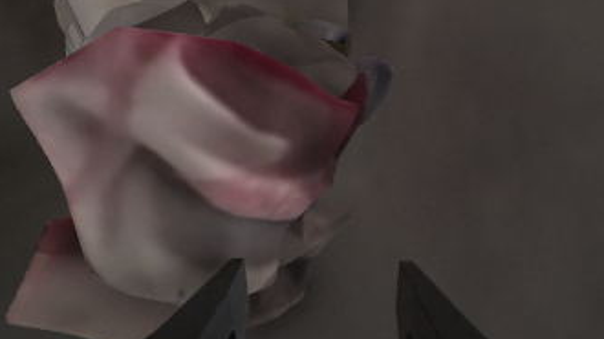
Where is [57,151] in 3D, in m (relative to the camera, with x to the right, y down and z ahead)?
(-0.047, -0.004, 0.094)

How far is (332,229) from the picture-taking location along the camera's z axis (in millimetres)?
164

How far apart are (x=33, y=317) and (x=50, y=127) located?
0.184 ft

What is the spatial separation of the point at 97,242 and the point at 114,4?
9.6 centimetres

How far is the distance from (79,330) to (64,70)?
0.075m

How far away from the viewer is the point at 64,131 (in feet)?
0.304

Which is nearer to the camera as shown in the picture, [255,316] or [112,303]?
[112,303]

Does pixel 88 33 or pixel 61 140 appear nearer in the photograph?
pixel 61 140

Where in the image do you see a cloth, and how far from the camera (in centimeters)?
[127,138], 9.2 centimeters

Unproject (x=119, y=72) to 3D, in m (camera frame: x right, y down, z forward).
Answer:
(-0.032, -0.017, 0.084)

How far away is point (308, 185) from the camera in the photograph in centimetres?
11.8

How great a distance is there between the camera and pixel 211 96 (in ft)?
0.271

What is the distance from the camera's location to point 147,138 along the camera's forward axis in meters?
0.088

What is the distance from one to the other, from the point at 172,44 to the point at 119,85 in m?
0.012

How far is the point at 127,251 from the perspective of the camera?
105 millimetres

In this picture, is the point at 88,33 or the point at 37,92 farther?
the point at 88,33

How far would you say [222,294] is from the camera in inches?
3.49

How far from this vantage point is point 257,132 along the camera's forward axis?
9.1cm
